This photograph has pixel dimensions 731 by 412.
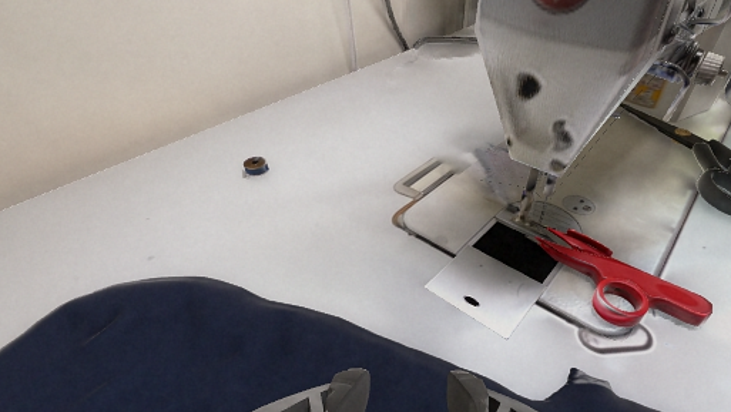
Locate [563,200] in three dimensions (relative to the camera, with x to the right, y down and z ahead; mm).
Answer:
(170, -4, 322)

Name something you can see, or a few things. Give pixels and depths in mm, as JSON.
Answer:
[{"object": "red thread snips", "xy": [593, 263], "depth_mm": 250}, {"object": "sewing machine slide plate", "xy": [476, 294], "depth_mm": 251}]

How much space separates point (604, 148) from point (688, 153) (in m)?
0.08

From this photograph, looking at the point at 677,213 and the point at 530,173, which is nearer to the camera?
the point at 530,173

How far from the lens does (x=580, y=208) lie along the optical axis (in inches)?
12.27

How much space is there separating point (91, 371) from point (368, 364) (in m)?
0.14

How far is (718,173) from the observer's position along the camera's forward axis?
31.7 centimetres

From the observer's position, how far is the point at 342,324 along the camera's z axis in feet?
0.76

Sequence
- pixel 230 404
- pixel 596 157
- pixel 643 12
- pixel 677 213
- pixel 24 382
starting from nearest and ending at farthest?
pixel 643 12 → pixel 230 404 → pixel 24 382 → pixel 677 213 → pixel 596 157

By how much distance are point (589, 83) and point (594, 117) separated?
0.02m

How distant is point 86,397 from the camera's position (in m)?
0.20

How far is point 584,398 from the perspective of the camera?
0.18 meters

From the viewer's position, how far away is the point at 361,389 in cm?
10.4

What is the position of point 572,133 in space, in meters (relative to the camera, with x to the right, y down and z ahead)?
(0.118, -0.041, 0.217)

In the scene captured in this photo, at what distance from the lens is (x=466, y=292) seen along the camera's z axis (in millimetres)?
253

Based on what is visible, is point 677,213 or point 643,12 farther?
point 677,213

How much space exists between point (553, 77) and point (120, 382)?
27.1 centimetres

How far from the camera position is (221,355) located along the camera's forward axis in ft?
0.71
